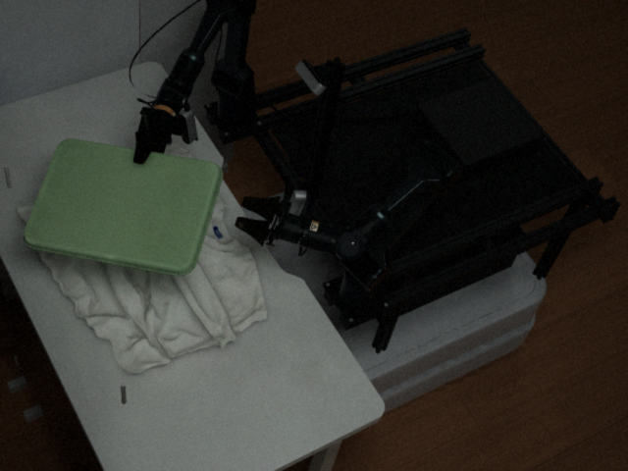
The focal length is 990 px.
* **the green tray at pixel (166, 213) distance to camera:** 2.0 m.
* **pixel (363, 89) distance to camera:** 2.7 m.
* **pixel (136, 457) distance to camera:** 2.0 m.
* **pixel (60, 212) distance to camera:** 2.0 m.
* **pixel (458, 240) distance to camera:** 2.4 m.
